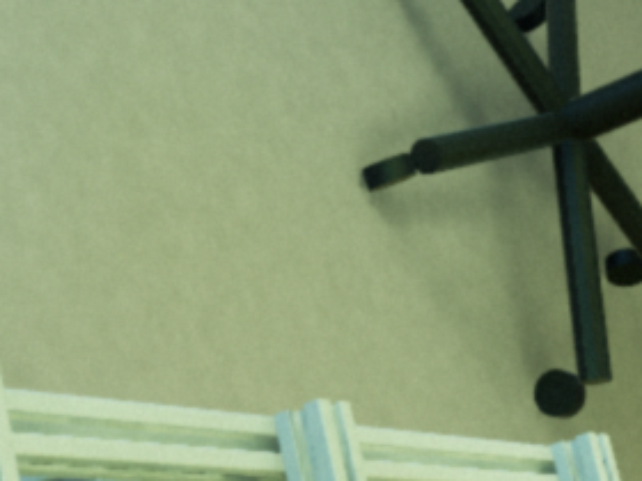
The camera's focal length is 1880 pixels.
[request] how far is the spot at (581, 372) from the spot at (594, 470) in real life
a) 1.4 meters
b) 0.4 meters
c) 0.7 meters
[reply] a) 1.4 meters
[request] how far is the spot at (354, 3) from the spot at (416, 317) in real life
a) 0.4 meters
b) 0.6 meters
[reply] a) 0.4 meters
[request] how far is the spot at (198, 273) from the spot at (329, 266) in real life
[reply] 0.2 meters.
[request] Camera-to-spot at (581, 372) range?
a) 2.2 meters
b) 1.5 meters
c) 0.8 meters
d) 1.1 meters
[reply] a) 2.2 meters
